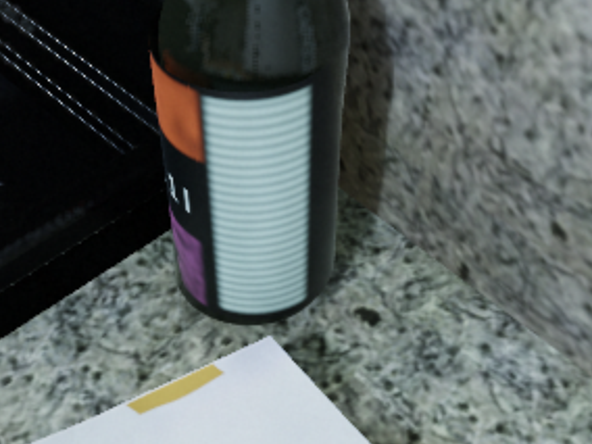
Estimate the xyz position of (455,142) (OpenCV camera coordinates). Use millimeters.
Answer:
(77, -39, 470)

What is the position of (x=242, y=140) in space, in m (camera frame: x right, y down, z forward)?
(-0.022, -0.034, 0.398)

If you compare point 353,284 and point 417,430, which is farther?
point 353,284

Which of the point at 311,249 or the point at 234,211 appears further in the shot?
the point at 311,249

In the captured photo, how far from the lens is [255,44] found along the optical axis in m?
0.372

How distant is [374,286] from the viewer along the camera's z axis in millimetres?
525

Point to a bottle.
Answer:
[224, 90]

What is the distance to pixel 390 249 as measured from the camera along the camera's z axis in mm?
543

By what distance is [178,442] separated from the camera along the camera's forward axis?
1.312ft

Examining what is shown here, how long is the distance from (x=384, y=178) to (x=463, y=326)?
3.54 inches

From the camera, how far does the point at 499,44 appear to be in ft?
1.355

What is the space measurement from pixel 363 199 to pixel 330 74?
17.2cm

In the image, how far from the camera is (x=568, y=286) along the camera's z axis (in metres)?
0.464

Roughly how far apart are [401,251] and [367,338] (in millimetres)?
63

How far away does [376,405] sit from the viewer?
47.5cm

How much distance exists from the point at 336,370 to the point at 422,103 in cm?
14.0

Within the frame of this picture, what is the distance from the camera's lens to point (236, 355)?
17.01 inches
